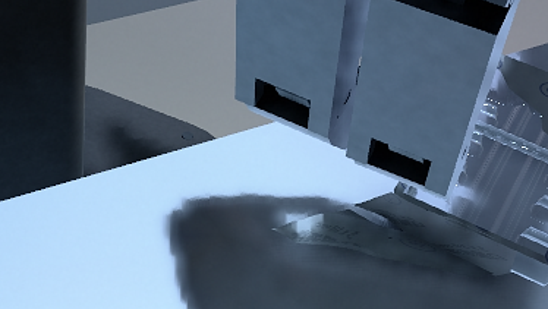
depth reading for the clear plastic tray at (494, 189) ... 46.0 cm.
the point at (347, 75) depth ... 23.1 cm.
the point at (163, 195) depth ... 42.8 cm.
the point at (415, 267) camera distance ... 42.0 cm.
distance the clear plastic tray at (494, 189) to the point at (185, 31) ... 145.1 cm.
